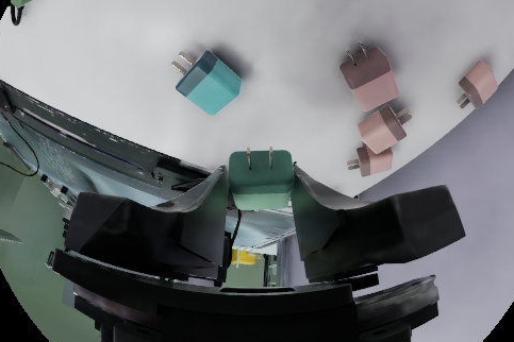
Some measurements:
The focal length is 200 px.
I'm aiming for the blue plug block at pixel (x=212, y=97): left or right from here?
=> Left.
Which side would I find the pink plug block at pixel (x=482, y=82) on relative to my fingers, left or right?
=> Right.
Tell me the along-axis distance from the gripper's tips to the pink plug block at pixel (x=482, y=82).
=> Approximately 4.1 centimeters.
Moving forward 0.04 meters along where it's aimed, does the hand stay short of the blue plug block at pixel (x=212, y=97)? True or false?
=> True.
